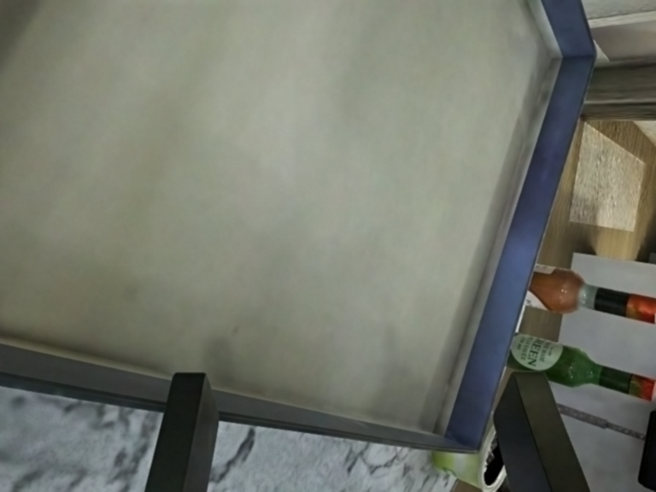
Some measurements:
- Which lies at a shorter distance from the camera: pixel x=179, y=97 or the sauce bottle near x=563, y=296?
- pixel x=179, y=97
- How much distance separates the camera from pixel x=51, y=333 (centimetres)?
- around 13.6 centimetres
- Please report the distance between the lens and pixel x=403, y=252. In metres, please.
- around 0.255 metres
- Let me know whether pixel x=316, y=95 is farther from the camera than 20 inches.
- no
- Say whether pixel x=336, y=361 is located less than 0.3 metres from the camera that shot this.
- yes
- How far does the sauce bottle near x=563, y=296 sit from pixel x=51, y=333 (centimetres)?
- around 51.9 centimetres
